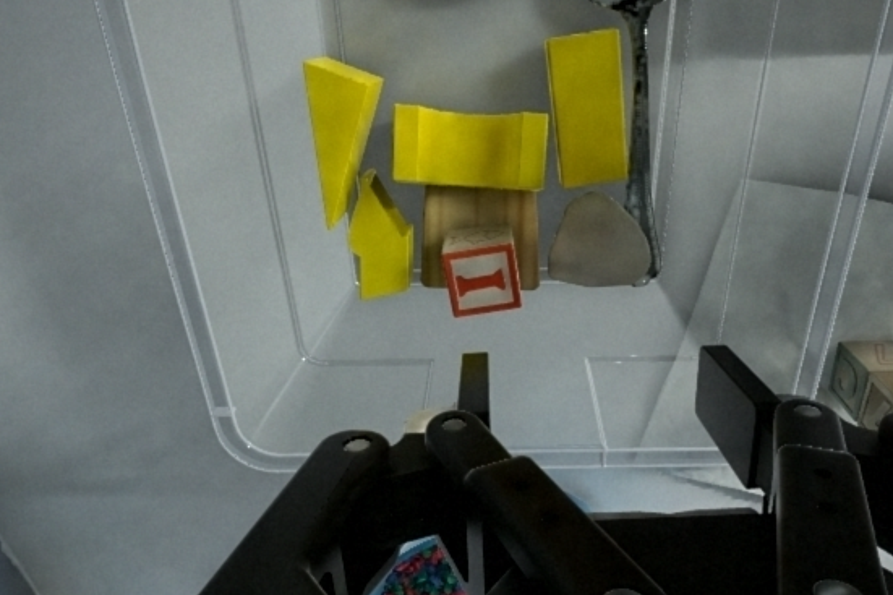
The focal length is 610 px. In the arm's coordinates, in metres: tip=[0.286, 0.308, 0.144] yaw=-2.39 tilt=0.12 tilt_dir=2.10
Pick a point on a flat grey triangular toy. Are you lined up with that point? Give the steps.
Flat grey triangular toy: pixel (584, 256)
Going straight down, the gripper lands at: (554, 238)
Offset right in the image ≈ 0.014 m
Offset up in the image ≈ -0.009 m
Image right, in the arm's axes = (cos(yaw), sin(yaw)) = (cos(-2.39), sin(-2.39)) = (-0.731, -0.683)
Image up, in the arm's axes = (-sin(yaw), cos(yaw)) = (0.683, -0.731)
Move = offset right × image right + offset up × image up = 0.014 × (-0.731, -0.683) + (-0.009) × (0.683, -0.731) = (-0.016, -0.003) m
New position = tip + move = (0.286, 0.308) + (-0.016, -0.003) = (0.270, 0.305) m
Length of the move = √((-0.016)² + (-0.003)²) = 0.016 m
Lined up (within 0.02 m)? 0.016 < 0.02, so yes
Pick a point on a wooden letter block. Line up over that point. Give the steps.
Wooden letter block: pixel (474, 256)
Going straight down, the gripper lands at: (554, 238)
Offset right in the image ≈ -0.037 m
Offset up in the image ≈ 0.004 m
Image right, in the arm's axes = (cos(yaw), sin(yaw)) = (cos(-2.39), sin(-2.39)) = (-0.731, -0.683)
Image up, in the arm's axes = (-sin(yaw), cos(yaw)) = (0.683, -0.731)
Move = offset right × image right + offset up × image up = -0.037 × (-0.731, -0.683) + 0.004 × (0.683, -0.731) = (0.030, 0.022) m
New position = tip + move = (0.286, 0.308) + (0.030, 0.022) = (0.316, 0.330) m
Length of the move = √(0.030² + 0.022²) = 0.037 m
Already lined up (within 0.02 m)? 0.037 ≥ 0.02, so no
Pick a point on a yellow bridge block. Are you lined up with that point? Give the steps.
Yellow bridge block: pixel (488, 143)
Going straight down, the gripper lands at: (554, 238)
Offset right in the image ≈ -0.030 m
Offset up in the image ≈ 0.046 m
Image right, in the arm's axes = (cos(yaw), sin(yaw)) = (cos(-2.39), sin(-2.39)) = (-0.731, -0.683)
Image up, in the arm's axes = (-sin(yaw), cos(yaw)) = (0.683, -0.731)
Move = offset right × image right + offset up × image up = -0.030 × (-0.731, -0.683) + 0.046 × (0.683, -0.731) = (0.053, -0.013) m
New position = tip + move = (0.286, 0.308) + (0.053, -0.013) = (0.339, 0.295) m
Length of the move = √(0.053² + (-0.013)²) = 0.055 m
Lined up (within 0.02 m)? 0.055 ≥ 0.02, so no
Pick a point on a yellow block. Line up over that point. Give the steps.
Yellow block: pixel (592, 93)
Going straight down, the gripper lands at: (554, 238)
Offset right in the image ≈ 0.013 m
Offset up in the image ≈ 0.065 m
Image right, in the arm's axes = (cos(yaw), sin(yaw)) = (cos(-2.39), sin(-2.39)) = (-0.731, -0.683)
Image up, in the arm's axes = (-sin(yaw), cos(yaw)) = (0.683, -0.731)
Move = offset right × image right + offset up × image up = 0.013 × (-0.731, -0.683) + 0.065 × (0.683, -0.731) = (0.035, -0.056) m
New position = tip + move = (0.286, 0.308) + (0.035, -0.056) = (0.321, 0.252) m
Length of the move = √(0.035² + (-0.056)²) = 0.066 m
Already lined up (within 0.02 m)? 0.066 ≥ 0.02, so no
